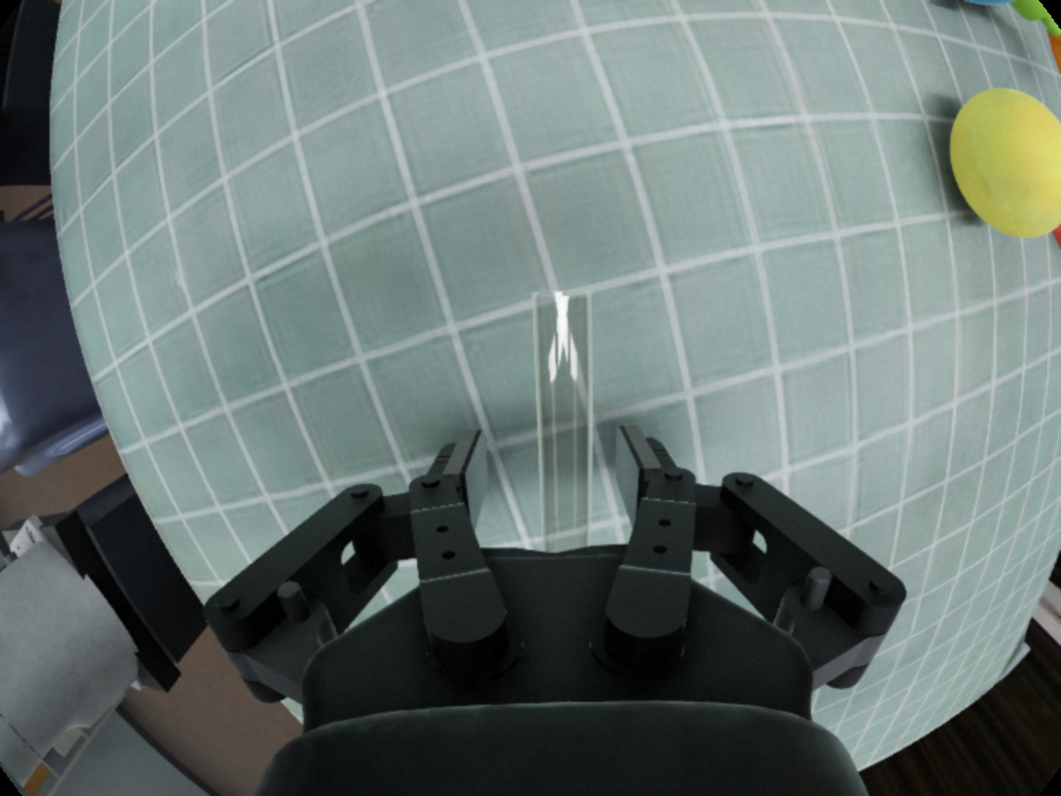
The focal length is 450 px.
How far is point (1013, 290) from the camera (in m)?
0.133
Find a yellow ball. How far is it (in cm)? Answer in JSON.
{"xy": [977, 170], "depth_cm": 9.4}
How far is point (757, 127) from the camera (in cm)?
12.8
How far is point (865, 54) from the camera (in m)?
0.110
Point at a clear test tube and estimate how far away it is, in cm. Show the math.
Location: (572, 397)
Endpoints: (537, 421), (592, 420)
Span in the image = √((592 - 537)² + (421 - 420)²) = 55 px
Real span ≈ 1.8 cm
Depth = focal length × real span / span in the image = 450 × 1.8 / 55 = 14.7 cm
